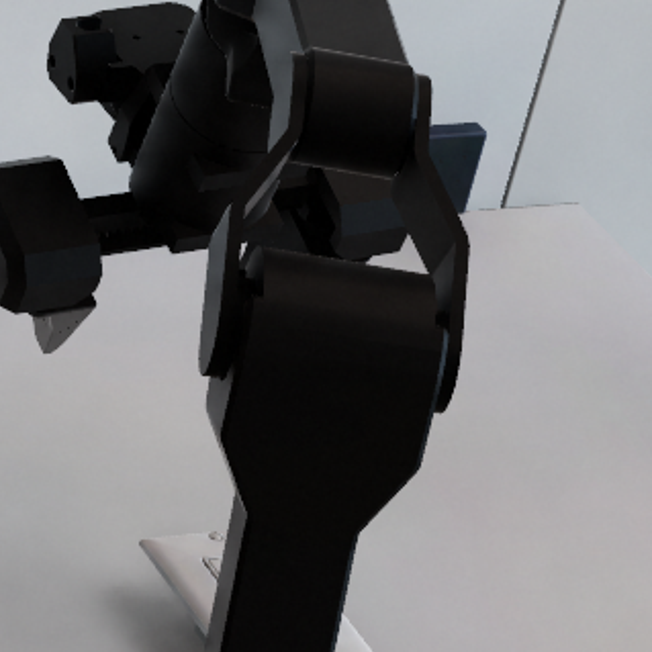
- I want to know how far the spot at (101, 556) is from the camera. [meters] Number only.
= 1.99
- Judging by depth only, is the spot at (446, 170) nearer to the viewer than the spot at (35, 628)?
= no
- Give me the depth of the spot at (477, 336). [meters] Number only.
= 2.24
- How far into the scene is the spot at (534, 438), counting from the camera, in meters? Number only.
= 2.16
